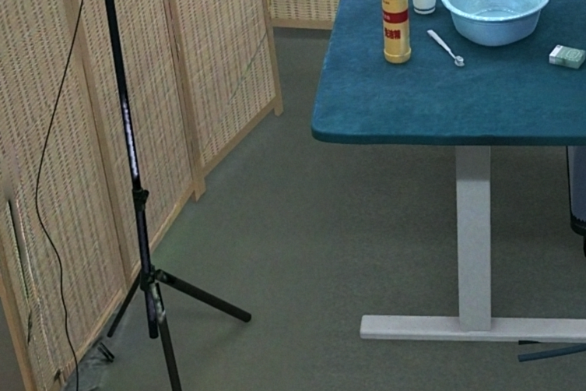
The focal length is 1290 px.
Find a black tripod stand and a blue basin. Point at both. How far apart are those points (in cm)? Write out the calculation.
Black tripod stand: pixel (140, 200), depth ≈ 298.3 cm
Blue basin: pixel (492, 8), depth ≈ 324.8 cm
Difference in the image plane ≈ 95.5 cm
Depth difference = 324.8 − 298.3 = 26.5 cm
Distance = √(difference in the image plane² + depth difference²) = √(95.5² + 26.5²) = 99.1 cm
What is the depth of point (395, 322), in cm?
336.8
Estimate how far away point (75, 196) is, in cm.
314.7
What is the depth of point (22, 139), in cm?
287.3
